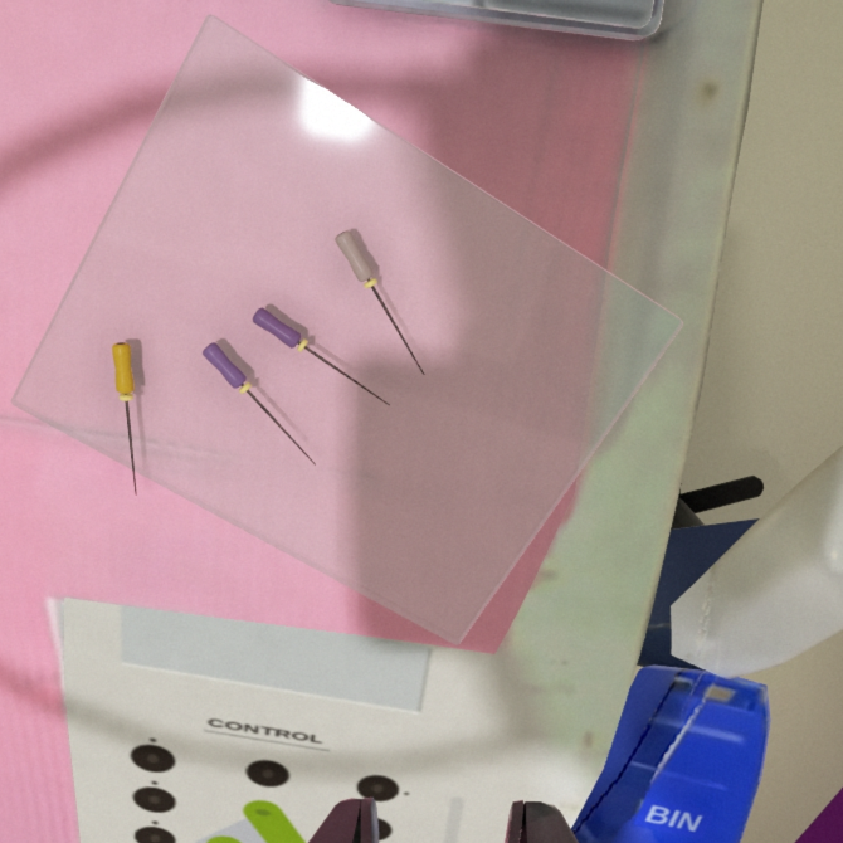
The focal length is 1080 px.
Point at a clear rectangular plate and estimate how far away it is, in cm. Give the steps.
Pixel: (271, 201)
Edges: (109, 207), (560, 500)
Apparent span = sqrt((560 - 109)^2 + (500 - 207)^2) = 538 px
True span: about 11.1 cm
Distance = focal length * true span / apparent span = 1080 * 11.1 / 538 = 22.3 cm
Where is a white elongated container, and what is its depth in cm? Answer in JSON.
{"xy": [787, 573], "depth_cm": 28.1}
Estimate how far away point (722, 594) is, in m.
0.306
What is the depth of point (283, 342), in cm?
22.4
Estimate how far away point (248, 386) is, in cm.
22.7
